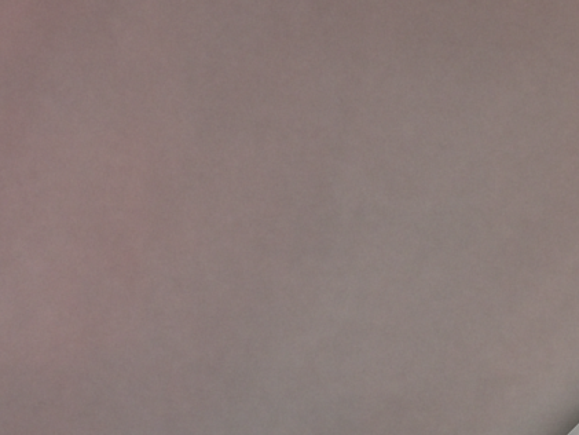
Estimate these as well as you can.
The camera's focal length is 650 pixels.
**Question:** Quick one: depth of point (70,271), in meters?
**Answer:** Approx. 0.097 meters.

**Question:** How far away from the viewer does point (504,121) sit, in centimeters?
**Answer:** Approx. 8.0 centimeters.

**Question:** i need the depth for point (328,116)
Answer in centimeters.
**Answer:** Approx. 8.3 centimeters.

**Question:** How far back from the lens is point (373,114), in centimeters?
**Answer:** Approx. 8.2 centimeters.

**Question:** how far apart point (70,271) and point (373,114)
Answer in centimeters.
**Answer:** Approx. 5.1 centimeters.

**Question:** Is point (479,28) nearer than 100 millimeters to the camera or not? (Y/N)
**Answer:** Y.

